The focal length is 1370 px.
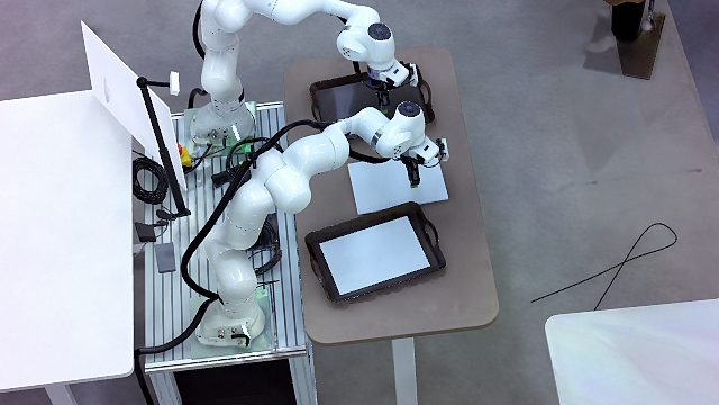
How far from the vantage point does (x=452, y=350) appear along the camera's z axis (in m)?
5.147

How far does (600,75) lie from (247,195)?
2.531m

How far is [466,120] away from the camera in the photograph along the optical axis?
5.826 metres

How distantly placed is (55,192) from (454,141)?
4.450 ft

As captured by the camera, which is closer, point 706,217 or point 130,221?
point 130,221

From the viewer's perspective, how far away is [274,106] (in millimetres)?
4933

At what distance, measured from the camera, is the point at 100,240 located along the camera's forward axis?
4487 mm

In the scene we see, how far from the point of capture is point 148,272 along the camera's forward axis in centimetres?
450.7

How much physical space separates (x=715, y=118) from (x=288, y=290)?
7.461 ft

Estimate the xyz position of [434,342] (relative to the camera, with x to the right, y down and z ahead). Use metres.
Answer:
(0.282, 0.529, 5.172)

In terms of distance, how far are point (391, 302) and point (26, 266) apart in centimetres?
120.8

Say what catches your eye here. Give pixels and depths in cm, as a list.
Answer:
- brown tray (345, 228): 437.3 cm

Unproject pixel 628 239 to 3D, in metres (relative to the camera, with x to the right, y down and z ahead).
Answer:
(1.065, 0.144, 5.413)

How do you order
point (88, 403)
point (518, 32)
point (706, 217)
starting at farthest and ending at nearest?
point (518, 32) > point (706, 217) > point (88, 403)

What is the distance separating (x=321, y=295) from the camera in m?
4.236

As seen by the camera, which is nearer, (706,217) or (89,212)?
(89,212)

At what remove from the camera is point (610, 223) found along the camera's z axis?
17.926ft

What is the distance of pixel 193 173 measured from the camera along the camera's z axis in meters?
4.759
